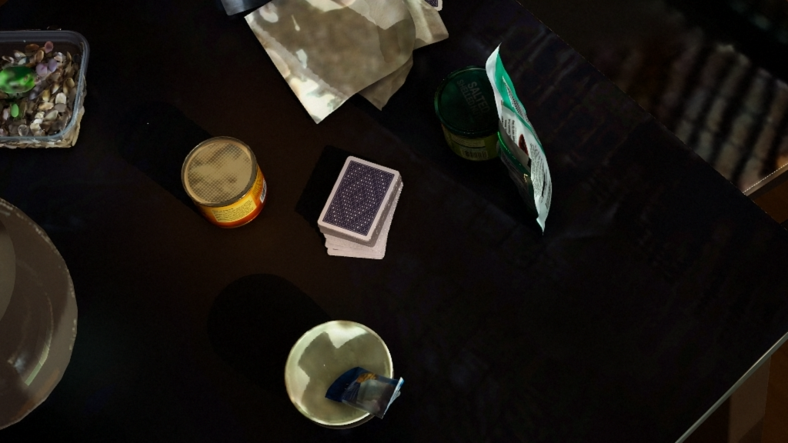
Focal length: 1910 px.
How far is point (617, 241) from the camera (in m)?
2.065
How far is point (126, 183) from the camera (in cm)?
217.8
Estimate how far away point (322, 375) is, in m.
2.036
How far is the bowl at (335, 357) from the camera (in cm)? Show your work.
Physical size ≈ 11.5 cm
Edges: (313, 422), (361, 324)
Apparent size = √((361 - 313)² + (422 - 324)²) = 109 px
Distance from the camera = focal length × physical size / apparent size = 1910 × 11.5 / 109 = 201.5 cm
